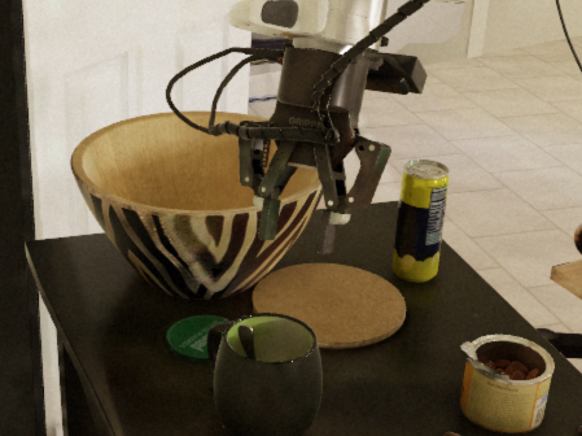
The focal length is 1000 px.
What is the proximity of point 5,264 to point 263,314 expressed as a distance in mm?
945

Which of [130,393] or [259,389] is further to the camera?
[130,393]

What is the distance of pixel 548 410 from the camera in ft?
3.406

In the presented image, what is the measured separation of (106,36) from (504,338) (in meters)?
1.038

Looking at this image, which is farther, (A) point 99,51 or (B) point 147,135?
(A) point 99,51

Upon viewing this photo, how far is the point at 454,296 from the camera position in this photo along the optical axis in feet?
4.056

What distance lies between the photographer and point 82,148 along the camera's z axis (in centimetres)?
120.3

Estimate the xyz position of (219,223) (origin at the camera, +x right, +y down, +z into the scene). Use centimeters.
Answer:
(-7.6, 0.6, 107.1)

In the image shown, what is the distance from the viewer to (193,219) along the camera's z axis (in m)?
1.064

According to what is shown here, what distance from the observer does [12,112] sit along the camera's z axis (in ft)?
5.368

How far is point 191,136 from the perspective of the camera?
1.331m

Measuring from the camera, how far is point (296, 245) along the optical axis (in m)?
1.334

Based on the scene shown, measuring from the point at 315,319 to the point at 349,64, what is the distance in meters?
0.420

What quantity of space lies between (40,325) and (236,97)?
0.729m

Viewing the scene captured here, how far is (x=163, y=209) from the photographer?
106.9 cm

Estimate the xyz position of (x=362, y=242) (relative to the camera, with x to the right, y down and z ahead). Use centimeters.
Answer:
(9.6, 3.2, 135.4)
